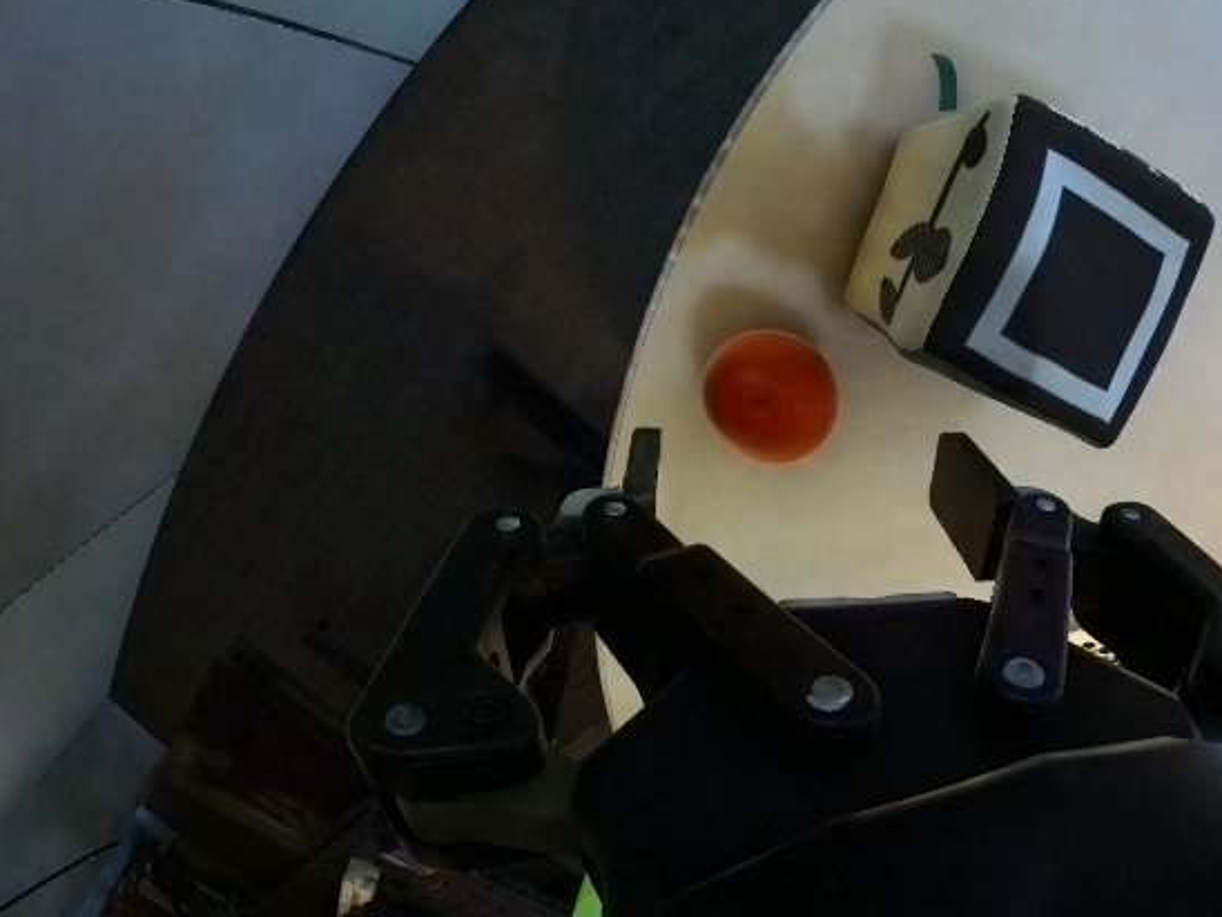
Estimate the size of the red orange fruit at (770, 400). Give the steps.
Actual size ≈ 4.4 cm
Edge pixels: (770, 330), (770, 464)
Apparent size = 464 - 330 = 134 px
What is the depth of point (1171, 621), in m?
0.097
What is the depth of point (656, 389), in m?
0.251
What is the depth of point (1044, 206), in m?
0.149
